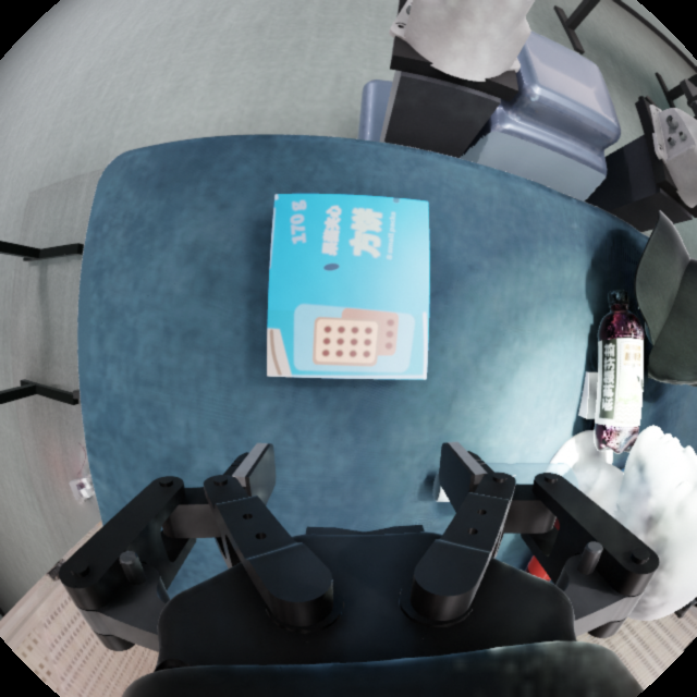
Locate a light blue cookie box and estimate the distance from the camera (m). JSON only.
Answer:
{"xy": [328, 278], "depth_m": 0.256}

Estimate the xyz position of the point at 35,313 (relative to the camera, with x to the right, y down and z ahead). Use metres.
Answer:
(-1.638, -0.185, 1.033)

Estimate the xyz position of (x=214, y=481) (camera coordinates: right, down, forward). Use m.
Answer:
(-0.044, 0.043, 0.089)

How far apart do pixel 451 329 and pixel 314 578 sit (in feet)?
0.986

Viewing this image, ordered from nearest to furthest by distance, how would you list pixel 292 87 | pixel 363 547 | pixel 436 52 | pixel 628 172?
pixel 363 547
pixel 436 52
pixel 628 172
pixel 292 87

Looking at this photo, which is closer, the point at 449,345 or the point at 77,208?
the point at 449,345

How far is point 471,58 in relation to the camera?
234 mm

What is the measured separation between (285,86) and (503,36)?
1.190 metres

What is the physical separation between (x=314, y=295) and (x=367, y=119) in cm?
77.6

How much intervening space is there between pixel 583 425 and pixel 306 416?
1.193 feet

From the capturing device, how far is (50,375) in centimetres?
106.3

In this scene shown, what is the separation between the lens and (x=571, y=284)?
314 millimetres

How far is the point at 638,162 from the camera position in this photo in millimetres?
341

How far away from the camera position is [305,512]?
33.0 cm

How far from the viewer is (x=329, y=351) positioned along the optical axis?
26.2 cm

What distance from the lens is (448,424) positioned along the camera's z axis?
1.063 feet

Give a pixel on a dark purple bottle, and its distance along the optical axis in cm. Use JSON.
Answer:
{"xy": [616, 417], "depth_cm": 26.1}

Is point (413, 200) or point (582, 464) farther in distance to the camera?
point (582, 464)

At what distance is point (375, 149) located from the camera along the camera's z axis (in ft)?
0.973
